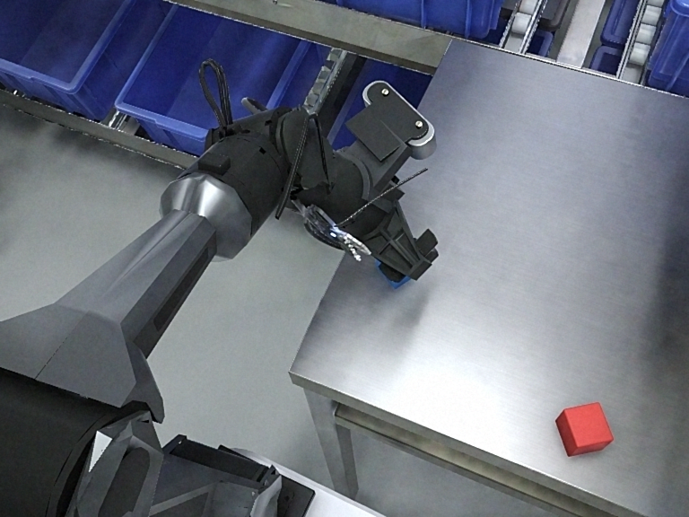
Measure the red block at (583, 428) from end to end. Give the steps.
True span ≈ 4.8 cm
Edges: (560, 436), (607, 421)
Span in the image = √((607 - 560)² + (436 - 421)²) = 49 px
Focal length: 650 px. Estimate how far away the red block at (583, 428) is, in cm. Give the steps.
Depth = focal length × true span / span in the image = 650 × 4.8 / 49 = 63.7 cm
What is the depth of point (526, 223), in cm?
77.2
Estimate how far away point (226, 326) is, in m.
1.595
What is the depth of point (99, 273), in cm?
31.5
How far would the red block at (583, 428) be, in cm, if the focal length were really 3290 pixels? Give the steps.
Depth = focal length × true span / span in the image = 3290 × 4.8 / 49 = 322.3 cm
